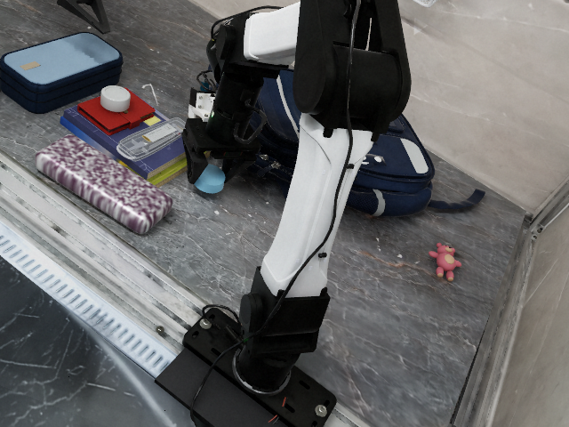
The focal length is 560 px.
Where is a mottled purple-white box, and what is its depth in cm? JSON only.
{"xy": [81, 175], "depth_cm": 79.8}
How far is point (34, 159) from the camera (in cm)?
83.8
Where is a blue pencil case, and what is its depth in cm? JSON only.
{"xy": [30, 72], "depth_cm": 88.4}
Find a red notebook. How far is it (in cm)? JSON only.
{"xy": [103, 119], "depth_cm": 89.1}
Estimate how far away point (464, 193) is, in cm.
118.2
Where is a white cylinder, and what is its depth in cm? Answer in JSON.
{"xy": [115, 100], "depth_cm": 89.4}
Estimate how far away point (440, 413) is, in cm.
76.5
